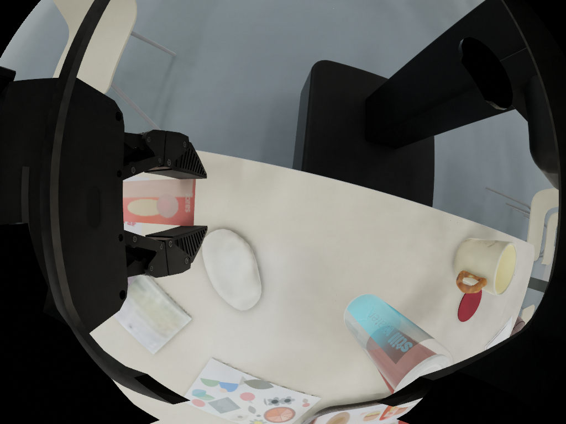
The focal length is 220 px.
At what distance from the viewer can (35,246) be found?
3.0 cm

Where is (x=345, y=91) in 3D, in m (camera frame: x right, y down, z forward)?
(0.227, -0.438, 0.706)

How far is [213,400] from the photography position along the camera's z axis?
0.274 metres

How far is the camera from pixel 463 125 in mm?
405

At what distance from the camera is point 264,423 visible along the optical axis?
0.943 ft

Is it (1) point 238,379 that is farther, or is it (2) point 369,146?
(2) point 369,146

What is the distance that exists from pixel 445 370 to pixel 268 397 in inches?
16.21

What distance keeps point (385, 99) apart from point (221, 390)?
0.828 meters

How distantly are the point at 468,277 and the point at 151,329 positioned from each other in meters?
0.518

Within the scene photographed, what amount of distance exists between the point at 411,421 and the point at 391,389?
1.036 ft

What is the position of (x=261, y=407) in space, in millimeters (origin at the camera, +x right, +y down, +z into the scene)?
(-39, 346, 285)

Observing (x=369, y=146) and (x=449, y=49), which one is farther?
(x=369, y=146)

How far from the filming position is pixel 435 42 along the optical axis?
322mm

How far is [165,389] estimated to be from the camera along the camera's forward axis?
0.41 inches

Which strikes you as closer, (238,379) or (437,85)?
(238,379)

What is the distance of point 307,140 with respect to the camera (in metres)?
0.700

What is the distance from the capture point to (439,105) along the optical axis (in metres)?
0.364

